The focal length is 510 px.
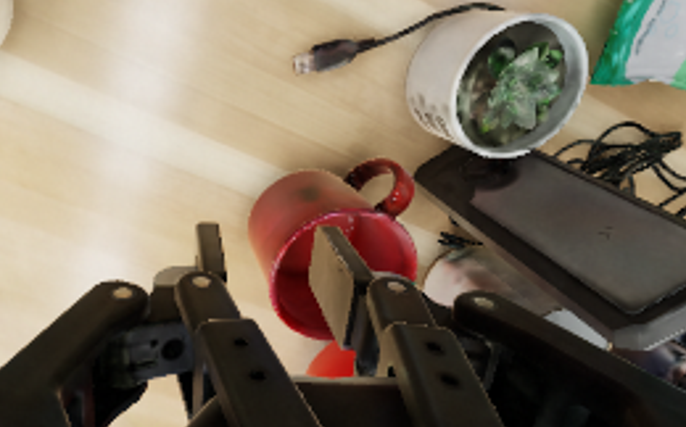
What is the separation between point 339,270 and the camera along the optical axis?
14.6 centimetres

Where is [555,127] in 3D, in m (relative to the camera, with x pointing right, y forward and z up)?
(0.107, 0.352, 0.050)

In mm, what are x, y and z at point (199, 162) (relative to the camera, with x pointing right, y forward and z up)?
(-103, 326, 34)

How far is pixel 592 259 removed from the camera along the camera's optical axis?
0.953 ft

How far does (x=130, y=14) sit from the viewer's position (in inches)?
10.77

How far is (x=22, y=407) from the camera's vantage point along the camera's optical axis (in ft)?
0.223

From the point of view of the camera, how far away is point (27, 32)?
252mm

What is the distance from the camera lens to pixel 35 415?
6.8cm

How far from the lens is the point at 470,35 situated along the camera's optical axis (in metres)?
0.318

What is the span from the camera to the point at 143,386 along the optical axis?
0.361ft
